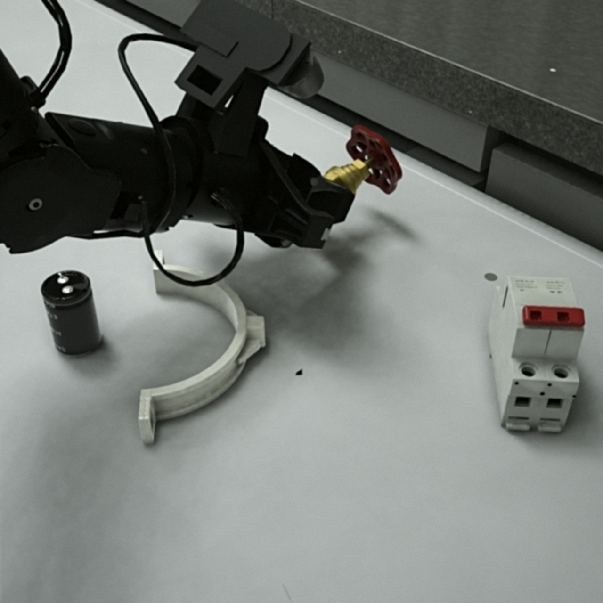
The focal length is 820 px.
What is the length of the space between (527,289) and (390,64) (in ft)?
0.87

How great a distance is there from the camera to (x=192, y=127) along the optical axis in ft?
1.47

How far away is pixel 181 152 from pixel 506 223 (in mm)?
269

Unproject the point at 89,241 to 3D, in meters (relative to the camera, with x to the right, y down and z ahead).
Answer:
(-0.149, -0.042, 0.574)

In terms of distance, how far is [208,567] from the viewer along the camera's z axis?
378 millimetres

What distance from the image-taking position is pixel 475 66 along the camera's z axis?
577 mm

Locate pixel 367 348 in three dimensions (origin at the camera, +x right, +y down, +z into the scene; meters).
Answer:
(0.040, 0.028, 0.491)

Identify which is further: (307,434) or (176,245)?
(176,245)

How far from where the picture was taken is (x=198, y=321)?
1.671 ft

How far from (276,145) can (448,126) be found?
0.466 feet

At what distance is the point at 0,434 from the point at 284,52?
25.1 centimetres

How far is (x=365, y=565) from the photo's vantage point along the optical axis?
379mm

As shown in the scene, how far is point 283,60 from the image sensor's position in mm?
417

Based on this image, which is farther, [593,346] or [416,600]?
[593,346]

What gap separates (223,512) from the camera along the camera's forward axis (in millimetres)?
401

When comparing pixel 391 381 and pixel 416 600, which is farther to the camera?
pixel 391 381

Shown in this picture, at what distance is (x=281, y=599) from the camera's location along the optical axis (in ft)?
1.20
